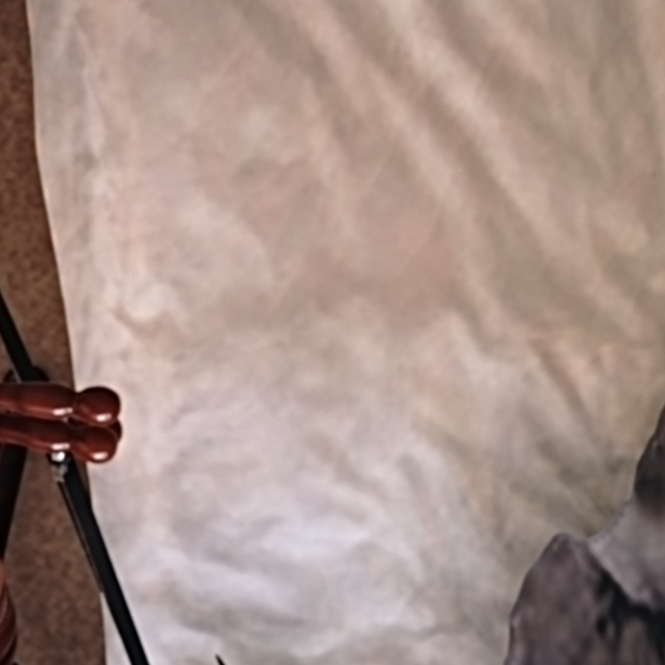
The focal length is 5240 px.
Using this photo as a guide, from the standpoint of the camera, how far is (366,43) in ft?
15.323

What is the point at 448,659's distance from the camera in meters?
4.565

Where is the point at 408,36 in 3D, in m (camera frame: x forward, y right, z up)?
(4.673, 0.068, 0.264)

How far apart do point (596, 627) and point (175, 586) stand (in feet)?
1.214

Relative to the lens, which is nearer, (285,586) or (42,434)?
(42,434)

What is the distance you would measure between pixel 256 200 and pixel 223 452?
22.9 cm

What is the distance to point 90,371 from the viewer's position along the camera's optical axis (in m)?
4.625

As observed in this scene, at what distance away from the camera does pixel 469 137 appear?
4.649 m

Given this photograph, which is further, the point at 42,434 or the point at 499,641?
the point at 499,641

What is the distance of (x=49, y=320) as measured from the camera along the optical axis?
5209 millimetres

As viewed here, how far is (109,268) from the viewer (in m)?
4.622

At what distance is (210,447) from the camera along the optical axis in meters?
4.574

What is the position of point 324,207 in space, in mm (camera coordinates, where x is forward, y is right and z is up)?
(4627, -7, 111)

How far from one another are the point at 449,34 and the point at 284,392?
1.189ft

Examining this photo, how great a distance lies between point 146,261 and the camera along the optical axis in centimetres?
460.9

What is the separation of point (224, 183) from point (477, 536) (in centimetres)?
38.4

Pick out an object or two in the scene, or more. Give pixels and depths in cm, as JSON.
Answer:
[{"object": "black clothes hanger", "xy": [71, 487], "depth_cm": 387.7}]
